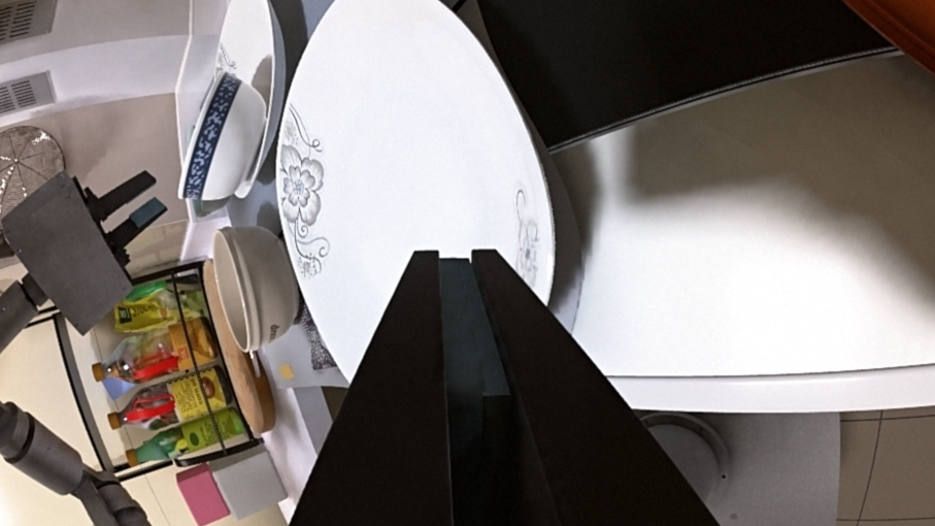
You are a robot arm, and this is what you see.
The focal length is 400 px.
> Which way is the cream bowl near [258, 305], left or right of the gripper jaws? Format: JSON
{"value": "left"}
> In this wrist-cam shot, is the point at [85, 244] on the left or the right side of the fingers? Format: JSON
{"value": "left"}
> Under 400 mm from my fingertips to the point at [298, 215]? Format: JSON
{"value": true}
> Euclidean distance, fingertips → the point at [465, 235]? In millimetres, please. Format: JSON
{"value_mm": 110}
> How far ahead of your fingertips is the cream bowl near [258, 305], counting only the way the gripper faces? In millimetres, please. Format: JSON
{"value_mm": 240}
